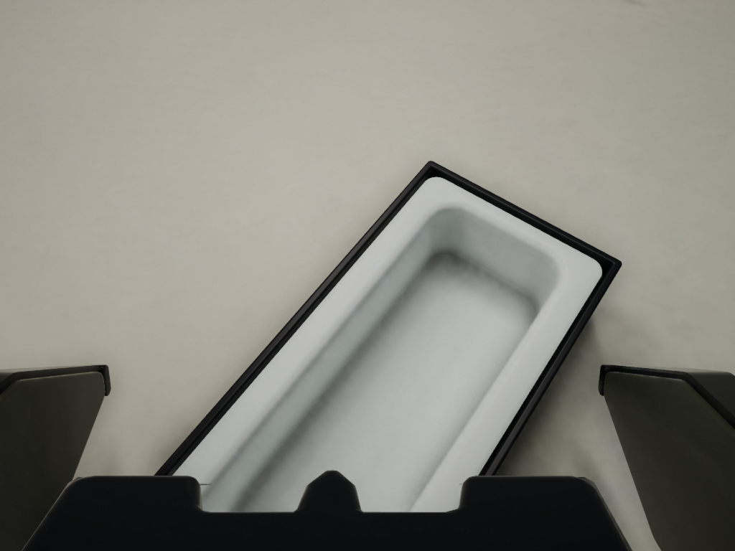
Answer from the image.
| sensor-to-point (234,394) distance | 4.8 inches |
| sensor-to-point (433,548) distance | 1.4 inches |
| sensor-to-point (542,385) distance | 4.9 inches |
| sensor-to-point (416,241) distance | 5.6 inches |
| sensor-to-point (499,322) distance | 5.9 inches |
